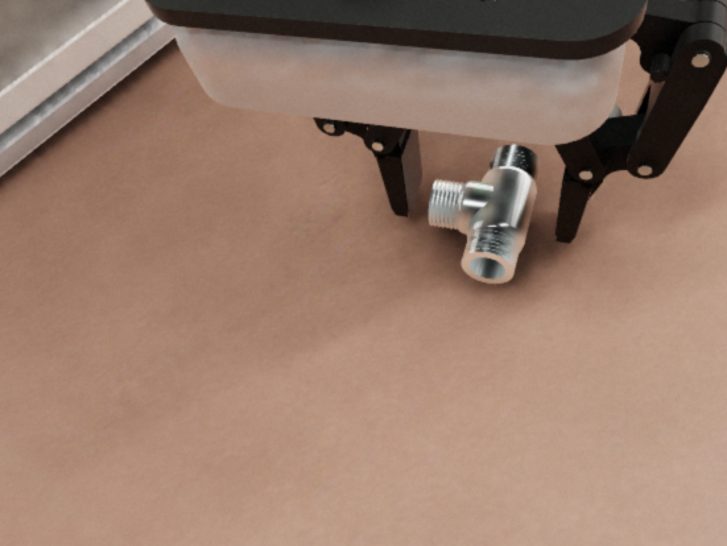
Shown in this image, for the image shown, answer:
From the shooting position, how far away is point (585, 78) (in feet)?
0.412

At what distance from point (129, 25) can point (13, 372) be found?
18.5 cm

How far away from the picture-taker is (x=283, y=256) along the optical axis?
315mm

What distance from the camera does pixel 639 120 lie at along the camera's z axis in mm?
249

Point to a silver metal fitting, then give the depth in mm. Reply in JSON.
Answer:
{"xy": [483, 203], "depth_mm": 289}

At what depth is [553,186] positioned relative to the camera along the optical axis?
0.318 metres

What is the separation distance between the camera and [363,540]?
0.804 ft

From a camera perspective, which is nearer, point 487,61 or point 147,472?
point 487,61

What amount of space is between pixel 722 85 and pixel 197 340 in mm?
260

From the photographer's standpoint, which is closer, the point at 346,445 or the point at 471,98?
the point at 471,98

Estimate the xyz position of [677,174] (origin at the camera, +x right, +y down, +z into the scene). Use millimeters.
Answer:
(132, -41, 313)

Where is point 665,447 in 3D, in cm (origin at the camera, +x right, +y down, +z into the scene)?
(10.1, 5.9, 25.0)

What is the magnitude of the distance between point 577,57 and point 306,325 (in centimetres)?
19.2

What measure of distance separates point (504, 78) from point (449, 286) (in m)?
0.173

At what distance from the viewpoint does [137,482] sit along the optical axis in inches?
10.47

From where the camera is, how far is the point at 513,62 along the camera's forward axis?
4.92 inches

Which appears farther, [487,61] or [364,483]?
[364,483]

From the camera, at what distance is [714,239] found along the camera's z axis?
29.3 centimetres
